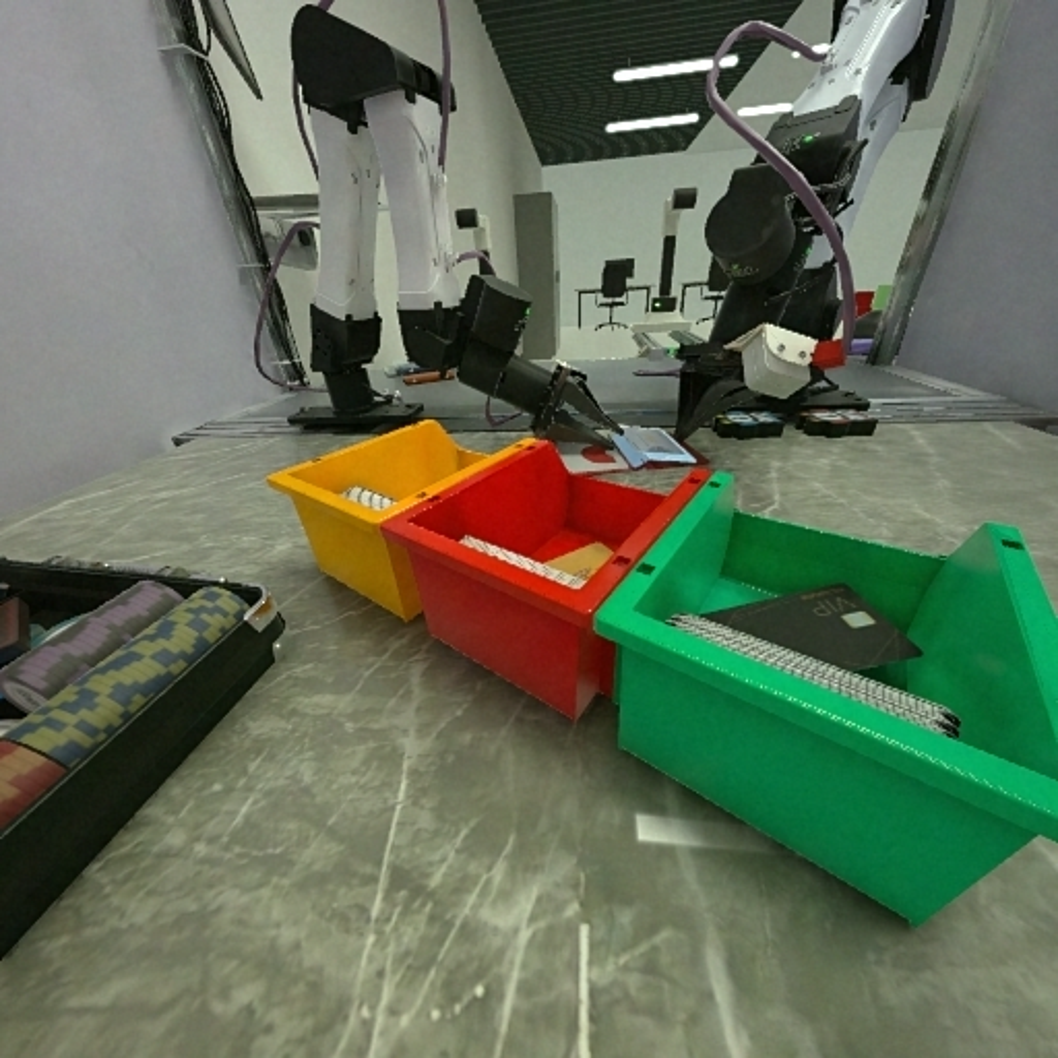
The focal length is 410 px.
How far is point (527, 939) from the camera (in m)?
0.131
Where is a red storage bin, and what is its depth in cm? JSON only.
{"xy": [542, 660], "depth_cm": 18.5}
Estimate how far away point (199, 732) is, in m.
0.193
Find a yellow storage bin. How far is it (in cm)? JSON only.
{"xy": [385, 571], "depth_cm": 24.2}
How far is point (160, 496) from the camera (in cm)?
45.5
